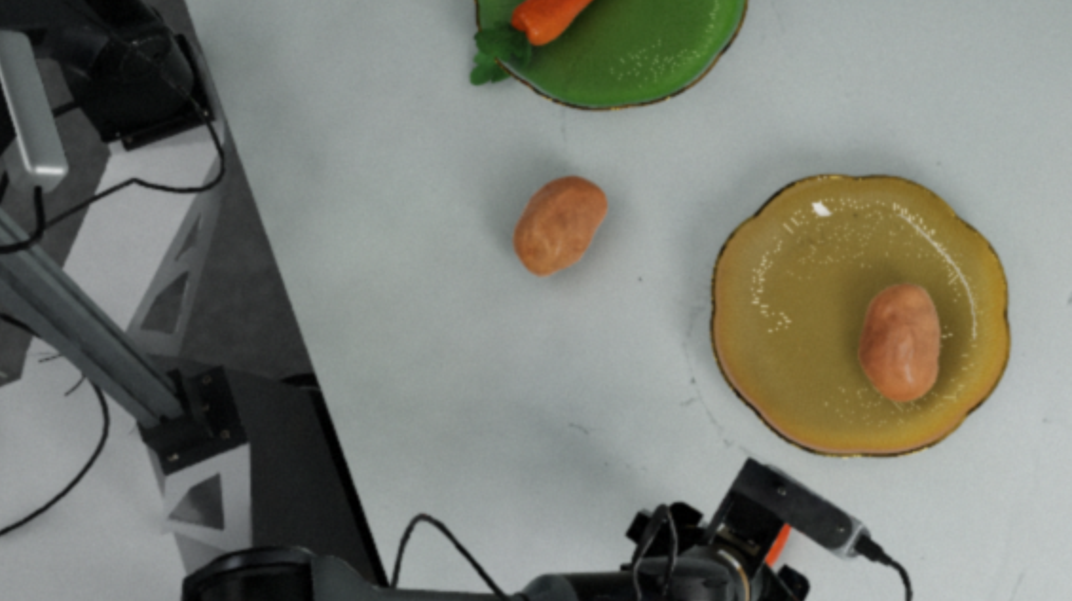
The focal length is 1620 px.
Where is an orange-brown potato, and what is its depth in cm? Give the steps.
Location: (907, 313)
Endpoints: (893, 399), (905, 282)
Size in pixels = sqrt((905 - 893)**2 + (399 - 282)**2) = 118 px
Physical size ~ 9.4 cm
Distance from the camera = focal length * physical size / size in pixels = 1620 * 9.4 / 118 = 129.1 cm
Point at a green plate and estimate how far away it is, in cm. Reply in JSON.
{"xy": [625, 27], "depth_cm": 146.3}
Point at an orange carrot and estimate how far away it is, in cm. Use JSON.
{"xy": [568, 0], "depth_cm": 143.9}
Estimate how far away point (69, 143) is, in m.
2.250
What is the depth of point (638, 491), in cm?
129.7
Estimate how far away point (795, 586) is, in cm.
111.2
